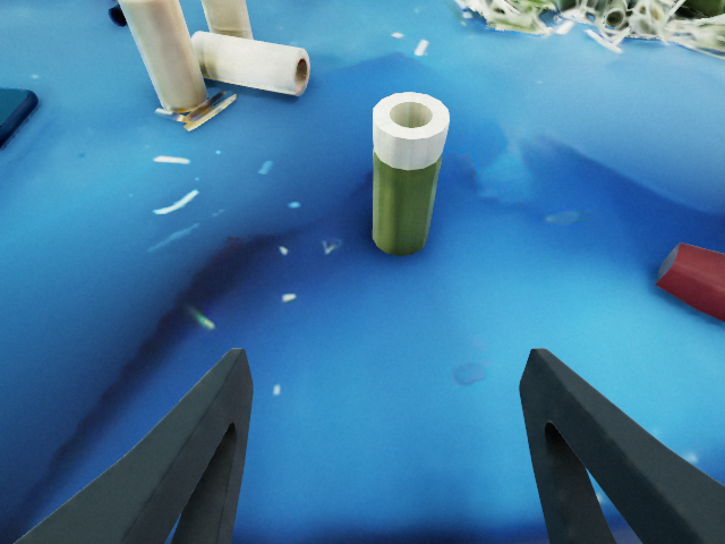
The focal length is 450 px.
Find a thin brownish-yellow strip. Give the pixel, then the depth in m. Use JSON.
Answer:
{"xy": [194, 120], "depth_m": 0.255}

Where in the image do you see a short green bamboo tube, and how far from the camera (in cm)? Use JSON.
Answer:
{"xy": [399, 118], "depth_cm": 16.6}

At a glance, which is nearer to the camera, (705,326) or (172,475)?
(172,475)

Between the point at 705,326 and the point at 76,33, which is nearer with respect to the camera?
the point at 705,326

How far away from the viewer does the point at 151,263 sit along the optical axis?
20.0 cm

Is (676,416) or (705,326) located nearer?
(676,416)

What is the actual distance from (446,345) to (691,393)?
89 millimetres

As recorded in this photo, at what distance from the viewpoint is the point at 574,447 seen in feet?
0.25

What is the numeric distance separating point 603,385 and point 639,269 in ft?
0.20

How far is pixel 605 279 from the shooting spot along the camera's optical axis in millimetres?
193

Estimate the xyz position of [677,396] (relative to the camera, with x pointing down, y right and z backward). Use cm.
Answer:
(4.5, 11.5, -16.4)

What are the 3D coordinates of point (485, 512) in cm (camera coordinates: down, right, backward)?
(7.6, 3.9, -14.2)

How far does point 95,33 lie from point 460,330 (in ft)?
1.08

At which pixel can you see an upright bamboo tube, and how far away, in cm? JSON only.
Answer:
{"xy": [150, 18], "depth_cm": 22.1}

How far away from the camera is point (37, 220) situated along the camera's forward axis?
0.709ft

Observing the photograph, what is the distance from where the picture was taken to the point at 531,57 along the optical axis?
296 mm

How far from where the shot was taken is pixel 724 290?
0.17 metres

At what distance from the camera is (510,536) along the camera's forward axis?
14.0cm

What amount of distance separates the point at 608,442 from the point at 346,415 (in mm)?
106

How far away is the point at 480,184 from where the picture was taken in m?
0.23
